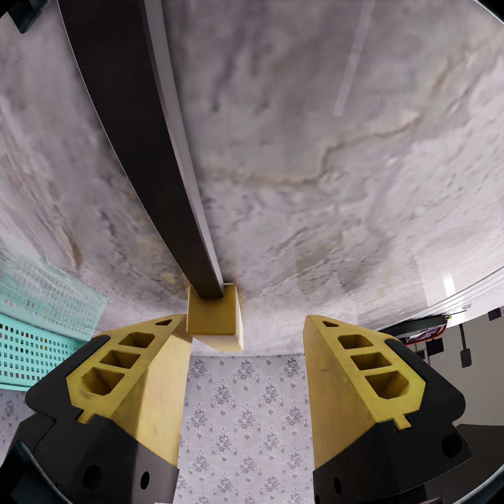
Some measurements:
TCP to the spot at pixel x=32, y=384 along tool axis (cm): 1.2
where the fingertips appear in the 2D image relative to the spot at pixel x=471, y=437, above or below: above
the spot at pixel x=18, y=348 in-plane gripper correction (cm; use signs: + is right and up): -35.9, -16.1
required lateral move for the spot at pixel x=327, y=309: right
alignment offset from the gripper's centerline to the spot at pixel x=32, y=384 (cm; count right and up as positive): -34.3, -21.2
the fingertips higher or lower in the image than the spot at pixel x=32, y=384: higher
